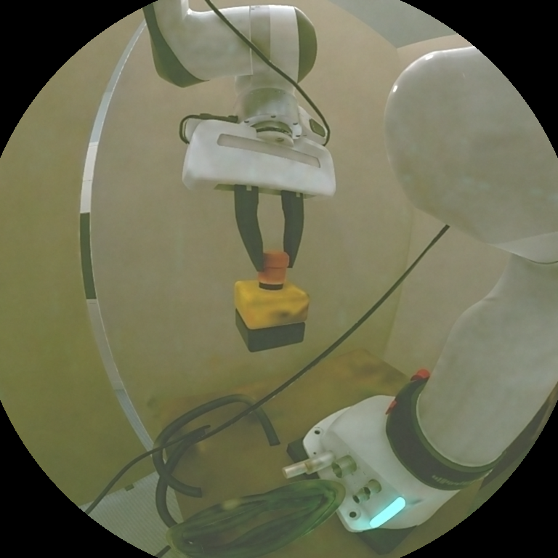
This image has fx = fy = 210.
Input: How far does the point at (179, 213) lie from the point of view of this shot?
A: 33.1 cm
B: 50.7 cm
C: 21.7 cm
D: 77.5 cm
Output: A: 33.1 cm
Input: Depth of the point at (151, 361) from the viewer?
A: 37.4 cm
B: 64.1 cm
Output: A: 37.4 cm
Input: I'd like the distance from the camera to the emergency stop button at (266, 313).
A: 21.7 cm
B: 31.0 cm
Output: A: 21.7 cm
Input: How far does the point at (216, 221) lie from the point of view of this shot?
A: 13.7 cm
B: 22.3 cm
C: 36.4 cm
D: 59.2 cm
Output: C: 36.4 cm
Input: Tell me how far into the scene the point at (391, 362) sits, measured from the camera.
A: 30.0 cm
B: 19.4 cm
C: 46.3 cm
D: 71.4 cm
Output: D: 71.4 cm
